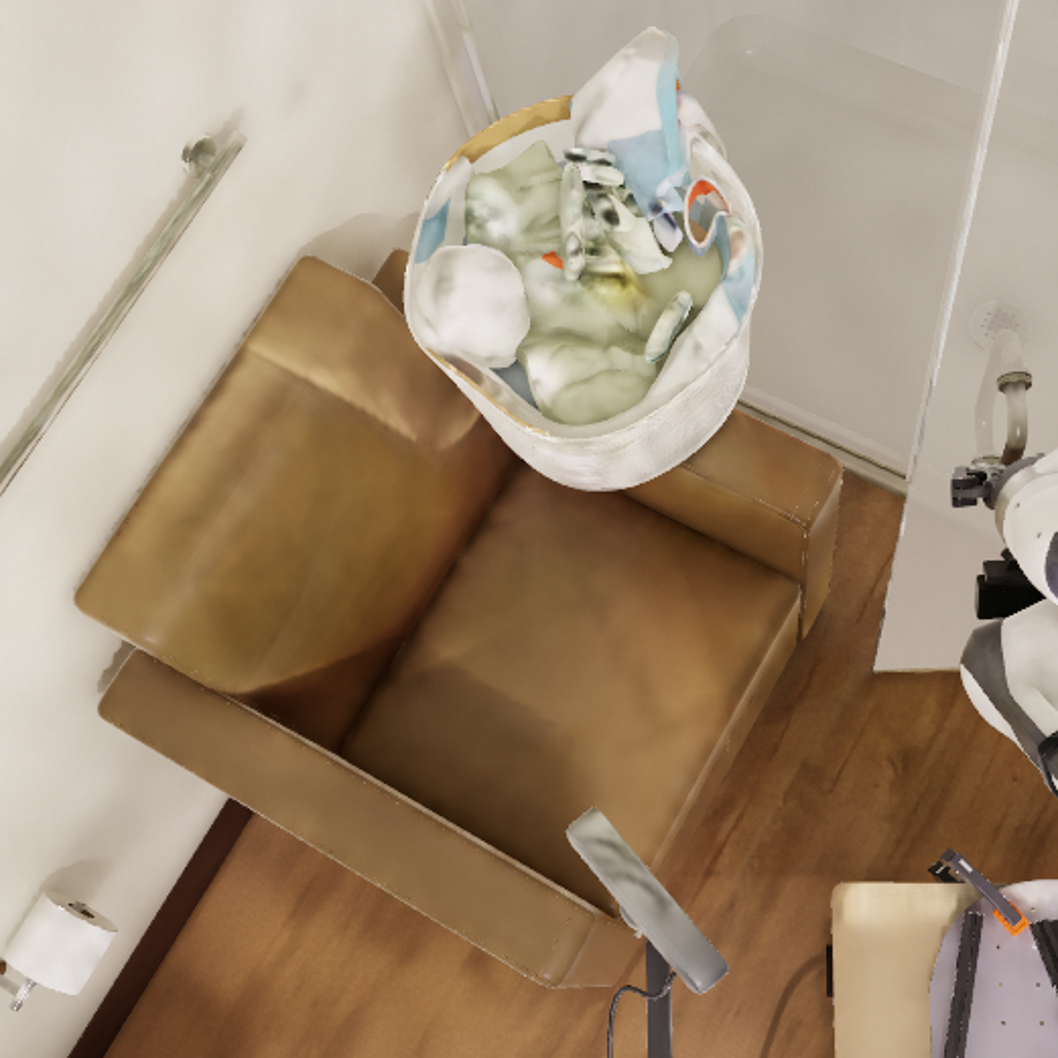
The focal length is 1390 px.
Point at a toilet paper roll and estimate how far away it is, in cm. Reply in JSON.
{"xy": [55, 931], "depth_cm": 192.3}
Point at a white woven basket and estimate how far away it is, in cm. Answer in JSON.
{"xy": [630, 464], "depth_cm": 170.2}
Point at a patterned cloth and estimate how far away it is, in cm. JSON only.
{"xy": [583, 297], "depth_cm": 157.2}
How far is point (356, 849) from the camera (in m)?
1.733
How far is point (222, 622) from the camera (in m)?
1.769
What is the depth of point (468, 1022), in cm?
235.7
